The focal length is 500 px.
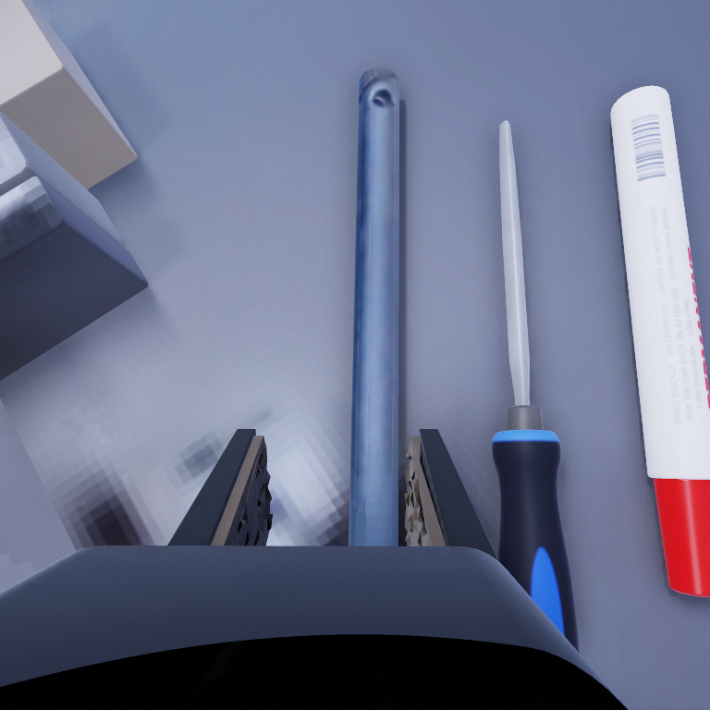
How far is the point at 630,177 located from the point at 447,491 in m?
0.123

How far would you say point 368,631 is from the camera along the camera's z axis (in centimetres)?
1.6

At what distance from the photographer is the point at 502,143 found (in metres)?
0.161

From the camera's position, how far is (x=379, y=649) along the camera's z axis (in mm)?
25

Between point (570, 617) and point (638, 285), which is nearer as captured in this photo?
point (570, 617)

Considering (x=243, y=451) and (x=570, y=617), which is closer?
(x=243, y=451)

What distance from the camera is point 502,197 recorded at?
15.7 centimetres

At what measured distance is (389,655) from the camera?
0.025m

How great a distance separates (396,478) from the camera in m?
0.139

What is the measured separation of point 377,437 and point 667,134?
4.98 inches

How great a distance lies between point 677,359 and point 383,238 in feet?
0.291

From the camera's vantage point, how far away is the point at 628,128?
15.4 centimetres

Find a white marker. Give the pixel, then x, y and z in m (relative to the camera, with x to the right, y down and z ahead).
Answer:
[645, 125], at (0.089, -0.070, 0.151)

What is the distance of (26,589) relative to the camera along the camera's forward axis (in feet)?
0.064

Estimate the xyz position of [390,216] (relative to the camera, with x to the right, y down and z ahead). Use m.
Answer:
(0.011, -0.043, 0.154)

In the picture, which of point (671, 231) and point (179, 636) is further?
point (671, 231)

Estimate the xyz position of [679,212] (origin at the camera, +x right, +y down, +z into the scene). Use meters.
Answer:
(0.095, -0.042, 0.145)
